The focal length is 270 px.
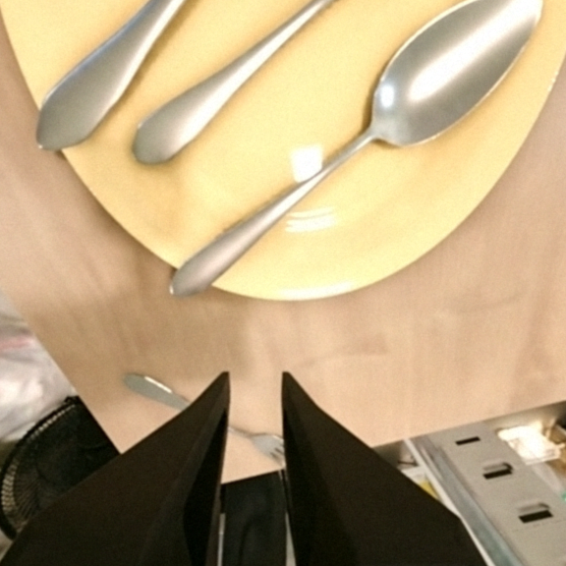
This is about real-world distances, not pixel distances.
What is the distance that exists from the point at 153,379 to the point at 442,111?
0.765 ft

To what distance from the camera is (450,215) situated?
158 millimetres

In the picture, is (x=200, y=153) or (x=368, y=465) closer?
(x=368, y=465)

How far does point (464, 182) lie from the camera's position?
0.155 m

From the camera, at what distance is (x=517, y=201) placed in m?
0.185

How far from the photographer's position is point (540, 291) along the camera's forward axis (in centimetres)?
21.2

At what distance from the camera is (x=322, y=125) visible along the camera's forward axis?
5.82 inches

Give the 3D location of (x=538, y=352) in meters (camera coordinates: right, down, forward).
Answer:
(0.210, 0.062, 0.234)

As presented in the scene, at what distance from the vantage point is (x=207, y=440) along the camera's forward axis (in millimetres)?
66

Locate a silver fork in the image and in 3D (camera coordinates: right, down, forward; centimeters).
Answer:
[141, 385], at (-10.5, 7.7, 17.9)

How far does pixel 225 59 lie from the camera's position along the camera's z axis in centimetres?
13.2

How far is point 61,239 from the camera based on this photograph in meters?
0.144

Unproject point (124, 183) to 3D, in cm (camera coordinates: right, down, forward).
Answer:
(-7.5, -4.4, 12.7)

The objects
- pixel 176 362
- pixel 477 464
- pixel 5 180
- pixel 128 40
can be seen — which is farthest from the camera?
pixel 477 464

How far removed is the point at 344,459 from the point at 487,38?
0.600ft

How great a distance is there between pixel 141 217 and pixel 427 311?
7.66 inches

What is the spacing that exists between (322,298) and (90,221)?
0.473 feet
